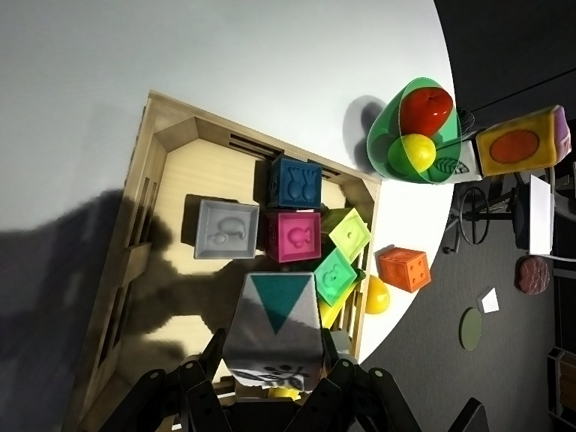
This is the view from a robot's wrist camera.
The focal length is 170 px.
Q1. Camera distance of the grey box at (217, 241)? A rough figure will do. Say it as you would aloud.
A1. Sixteen centimetres

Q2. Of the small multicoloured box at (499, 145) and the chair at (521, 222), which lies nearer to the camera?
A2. The small multicoloured box

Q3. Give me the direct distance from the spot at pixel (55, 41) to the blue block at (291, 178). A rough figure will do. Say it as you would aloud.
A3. Twenty-five centimetres

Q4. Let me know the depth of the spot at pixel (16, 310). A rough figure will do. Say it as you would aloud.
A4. Fifteen centimetres

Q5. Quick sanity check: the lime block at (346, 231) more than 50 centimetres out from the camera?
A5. Nope

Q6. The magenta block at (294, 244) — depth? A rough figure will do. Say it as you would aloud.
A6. Nineteen centimetres

